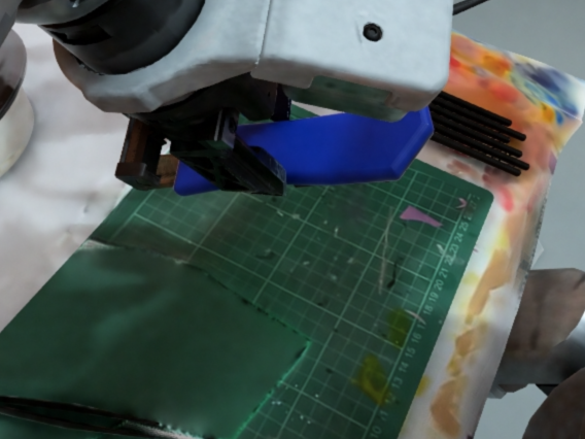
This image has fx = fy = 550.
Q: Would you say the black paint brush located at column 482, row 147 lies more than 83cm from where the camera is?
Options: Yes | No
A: No
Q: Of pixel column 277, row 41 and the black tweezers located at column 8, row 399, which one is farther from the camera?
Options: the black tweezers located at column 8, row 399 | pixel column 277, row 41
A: the black tweezers located at column 8, row 399
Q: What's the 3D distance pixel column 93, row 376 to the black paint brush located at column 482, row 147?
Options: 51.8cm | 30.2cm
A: 30.2cm
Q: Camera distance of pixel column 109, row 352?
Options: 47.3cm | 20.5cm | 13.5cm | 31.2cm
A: 31.2cm
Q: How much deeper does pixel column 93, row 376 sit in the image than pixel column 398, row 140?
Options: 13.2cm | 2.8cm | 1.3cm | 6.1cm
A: 6.1cm
